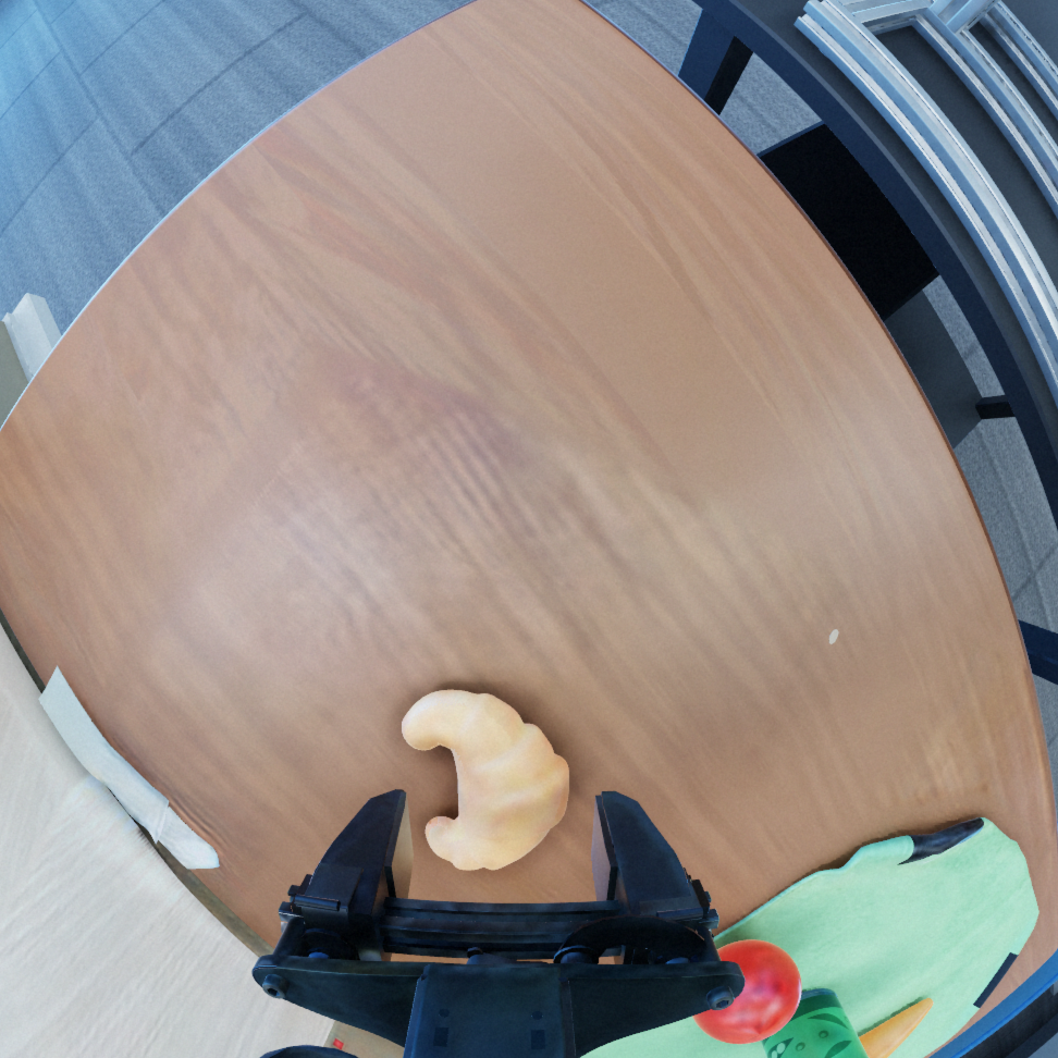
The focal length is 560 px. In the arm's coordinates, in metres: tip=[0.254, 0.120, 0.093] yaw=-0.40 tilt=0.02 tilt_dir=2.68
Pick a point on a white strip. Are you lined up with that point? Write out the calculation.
White strip: pixel (66, 715)
Spot straight below the gripper: (506, 780)
Offset right in the image ≈ -0.184 m
Offset up in the image ≈ 0.007 m
Image right, in the arm's axes = (cos(yaw), sin(yaw)) = (cos(-0.40), sin(-0.40)) = (0.921, -0.389)
Image up, in the arm's axes = (-sin(yaw), cos(yaw)) = (0.389, 0.921)
Move = offset right × image right + offset up × image up = -0.184 × (0.921, -0.389) + 0.007 × (0.389, 0.921) = (-0.167, 0.078) m
Goal = tip + move = (0.254, 0.120) + (-0.167, 0.078) = (0.087, 0.198) m
Distance to move = √((-0.167)² + 0.078²) = 0.184 m
Lined up (within 0.02 m)? 0.184 ≥ 0.02, so no
